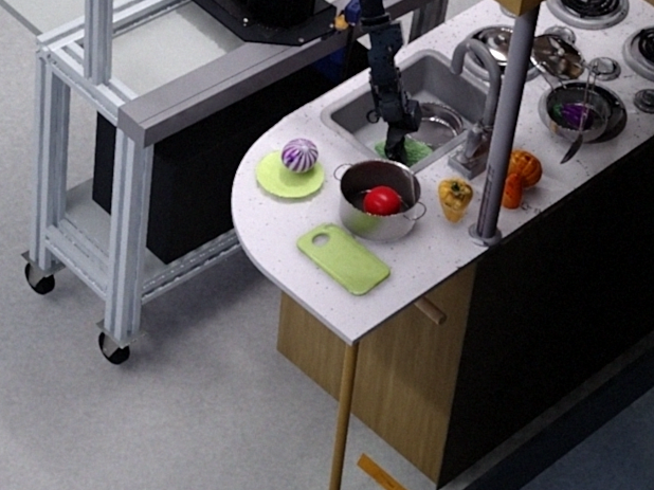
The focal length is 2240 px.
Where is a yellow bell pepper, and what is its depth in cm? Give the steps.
Location: (461, 196)
Edge pixels: (455, 177), (455, 223)
Span in pixels = 223 - 177 = 46 px
Real span ≈ 6.5 cm
Depth = focal length · real span / span in pixels = 2240 · 6.5 / 46 = 316.5 cm
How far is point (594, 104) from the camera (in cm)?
330.7
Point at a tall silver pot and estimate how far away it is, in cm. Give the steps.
Location: (350, 215)
Edge pixels: (338, 205), (421, 194)
Span in pixels = √((421 - 338)² + (205 - 194)²) = 84 px
Real span ≈ 11.6 cm
Depth = focal length · real span / span in pixels = 2240 · 11.6 / 84 = 309.3 cm
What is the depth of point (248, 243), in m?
3.094
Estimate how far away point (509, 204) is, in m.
3.169
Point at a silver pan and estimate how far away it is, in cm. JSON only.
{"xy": [576, 93], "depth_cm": 330.7}
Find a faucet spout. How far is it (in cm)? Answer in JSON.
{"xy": [491, 70], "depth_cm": 313.1}
